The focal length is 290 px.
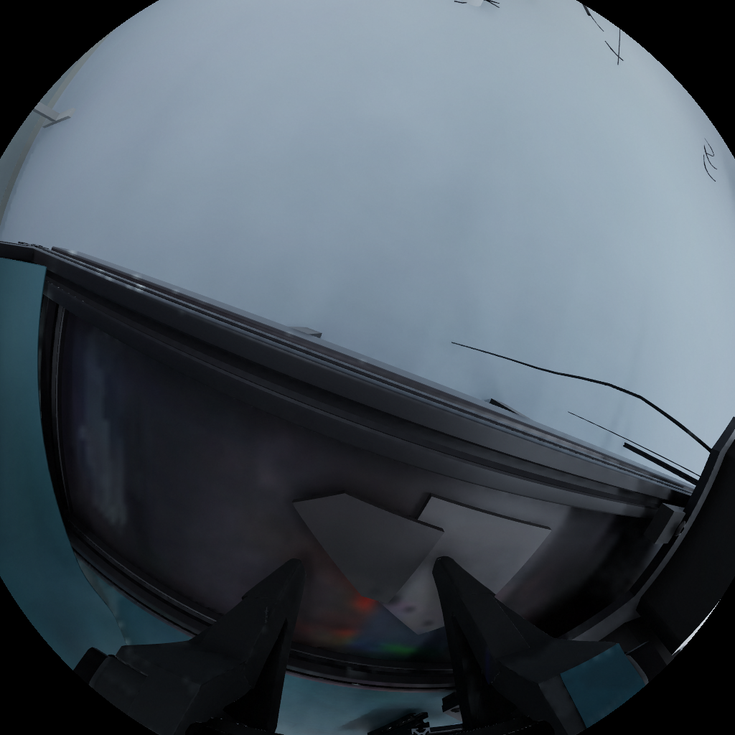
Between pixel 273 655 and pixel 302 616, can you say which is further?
pixel 302 616

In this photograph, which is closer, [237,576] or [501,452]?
[501,452]

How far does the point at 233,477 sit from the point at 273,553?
0.04 m

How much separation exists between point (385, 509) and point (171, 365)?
9.2 cm

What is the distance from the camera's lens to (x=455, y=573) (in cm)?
8.6

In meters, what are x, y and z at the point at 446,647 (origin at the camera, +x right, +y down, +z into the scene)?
(0.052, 0.185, 0.124)

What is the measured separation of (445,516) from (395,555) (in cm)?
2.6

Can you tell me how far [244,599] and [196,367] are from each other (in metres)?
0.08

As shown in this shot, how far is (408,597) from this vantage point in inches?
4.34

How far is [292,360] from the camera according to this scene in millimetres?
79

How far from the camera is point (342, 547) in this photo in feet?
0.33

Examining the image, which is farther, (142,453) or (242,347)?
(142,453)

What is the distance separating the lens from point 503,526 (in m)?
0.10

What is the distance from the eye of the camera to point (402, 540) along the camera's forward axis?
3.98 inches

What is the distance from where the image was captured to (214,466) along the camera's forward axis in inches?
4.17

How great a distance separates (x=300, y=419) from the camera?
0.267 ft

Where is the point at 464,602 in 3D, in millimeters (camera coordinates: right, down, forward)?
(32, 76, 69)

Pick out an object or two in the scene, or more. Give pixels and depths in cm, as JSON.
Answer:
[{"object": "plate", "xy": [392, 548], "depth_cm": 10.1}]
